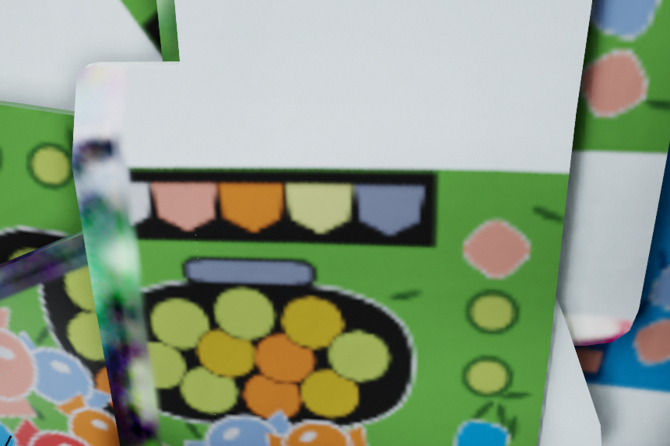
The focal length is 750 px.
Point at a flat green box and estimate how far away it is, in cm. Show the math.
Position in the image: (352, 139)
Opposite edges: (88, 266), (556, 292)
Apparent size = √((556 - 88)² + (292 - 266)²) = 469 px
Actual size ≈ 6.0 cm
Depth = focal length × actual size / apparent size = 750 × 6.0 / 469 = 9.6 cm
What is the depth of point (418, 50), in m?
0.082
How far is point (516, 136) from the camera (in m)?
0.085
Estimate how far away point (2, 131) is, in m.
0.101
